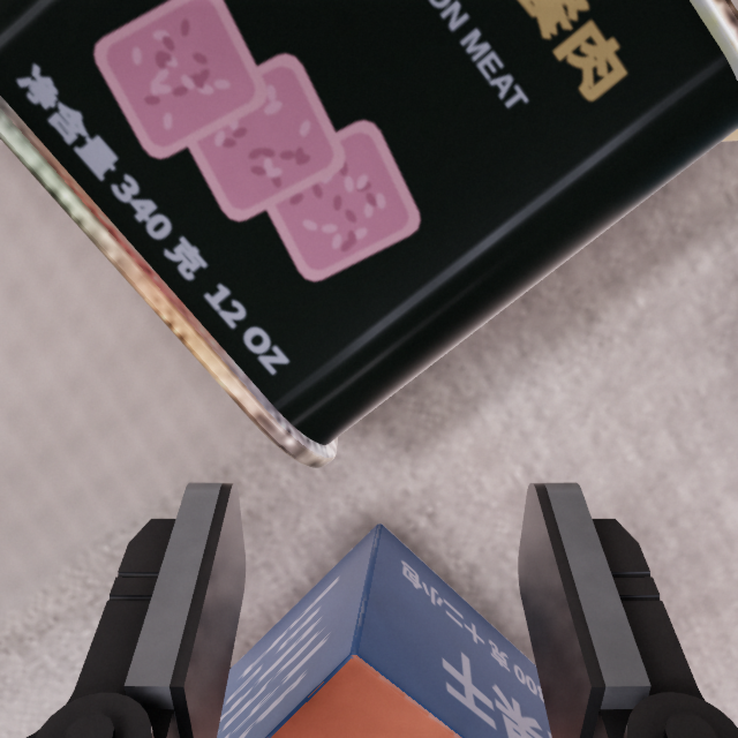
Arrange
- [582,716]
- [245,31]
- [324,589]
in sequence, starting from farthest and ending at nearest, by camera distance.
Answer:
[324,589] → [245,31] → [582,716]

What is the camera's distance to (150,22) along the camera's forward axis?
11.4cm

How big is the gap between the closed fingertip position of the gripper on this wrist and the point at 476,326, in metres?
0.039

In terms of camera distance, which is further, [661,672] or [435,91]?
[435,91]

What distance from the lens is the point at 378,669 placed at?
138mm

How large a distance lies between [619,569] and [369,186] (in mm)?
64

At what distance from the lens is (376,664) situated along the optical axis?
139 millimetres

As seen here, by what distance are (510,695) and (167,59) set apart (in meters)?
0.138

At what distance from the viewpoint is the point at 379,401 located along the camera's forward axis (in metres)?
0.137

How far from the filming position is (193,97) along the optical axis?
0.117 m

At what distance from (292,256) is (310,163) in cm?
1.4

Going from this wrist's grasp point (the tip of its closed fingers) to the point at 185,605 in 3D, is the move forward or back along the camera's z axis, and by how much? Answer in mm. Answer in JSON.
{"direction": "back", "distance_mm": 23}

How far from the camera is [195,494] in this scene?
0.382 ft

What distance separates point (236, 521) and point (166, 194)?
0.050m

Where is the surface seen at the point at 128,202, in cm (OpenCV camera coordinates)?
(-3.6, -2.5, 12.0)

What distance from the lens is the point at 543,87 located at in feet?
0.384

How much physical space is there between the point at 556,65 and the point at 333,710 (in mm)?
109

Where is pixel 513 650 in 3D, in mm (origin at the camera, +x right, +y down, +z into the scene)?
(34, 65, 189)

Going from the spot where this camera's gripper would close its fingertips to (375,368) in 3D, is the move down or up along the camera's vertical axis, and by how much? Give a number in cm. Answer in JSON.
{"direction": "up", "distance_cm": 2.7}

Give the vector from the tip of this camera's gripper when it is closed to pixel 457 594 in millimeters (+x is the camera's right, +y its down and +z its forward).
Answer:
(18, 25, 65)

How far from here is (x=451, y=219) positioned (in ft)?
0.399

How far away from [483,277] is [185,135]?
0.161 ft

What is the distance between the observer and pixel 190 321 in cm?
12.3

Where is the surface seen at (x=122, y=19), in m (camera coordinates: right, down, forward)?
(-0.034, -0.049, 0.114)

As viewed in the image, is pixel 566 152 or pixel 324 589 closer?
pixel 566 152

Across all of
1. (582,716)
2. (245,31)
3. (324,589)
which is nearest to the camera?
(582,716)

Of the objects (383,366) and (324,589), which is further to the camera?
(324,589)
